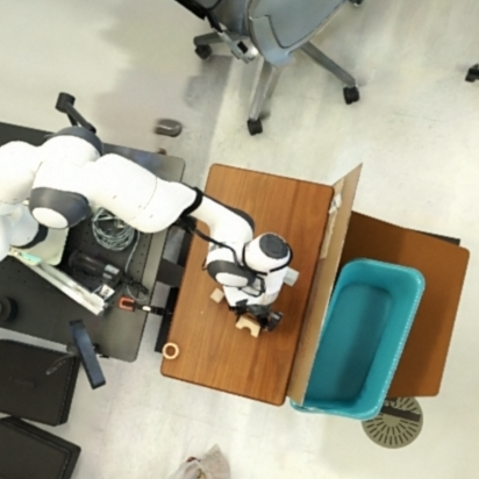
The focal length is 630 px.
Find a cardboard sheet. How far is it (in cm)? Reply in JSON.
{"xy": [330, 262], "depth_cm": 157.1}
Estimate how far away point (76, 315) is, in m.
1.817
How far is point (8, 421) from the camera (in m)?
2.460
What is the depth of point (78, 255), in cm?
178.8
